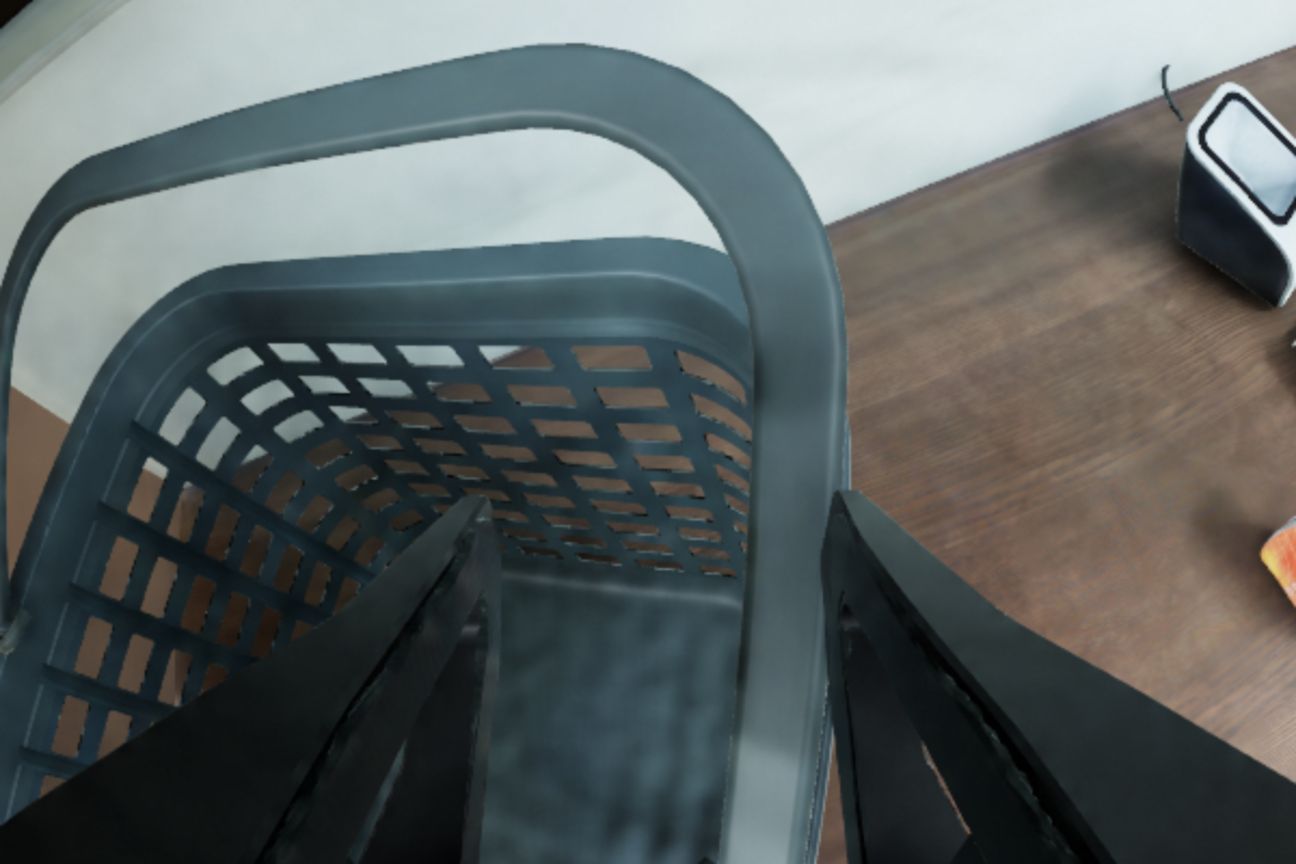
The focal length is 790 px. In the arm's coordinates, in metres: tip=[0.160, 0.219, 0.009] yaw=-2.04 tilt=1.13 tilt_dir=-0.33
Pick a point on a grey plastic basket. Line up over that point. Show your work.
Grey plastic basket: at (597, 739)
Going straight down, the gripper lands at: (763, 654)
Gap right in the image ≈ -0.124 m
Gap up in the image ≈ 0.003 m
Image right, in the arm's axes = (cos(yaw), sin(yaw)) = (cos(-2.04), sin(-2.04)) = (-0.452, -0.892)
Image up, in the arm's axes = (-sin(yaw), cos(yaw)) = (0.892, -0.452)
Move = gap right * image right + gap up * image up = -0.124 * (-0.452, -0.892) + 0.003 * (0.892, -0.452) = (0.059, 0.109) m
Goal = tip + move = (0.160, 0.219) + (0.059, 0.109) = (0.219, 0.328) m
Length of the move = sqrt(0.059^2 + 0.109^2) = 0.124 m
Lined up to begin with (within 0.02 m)? 0.124 >= 0.02, so no
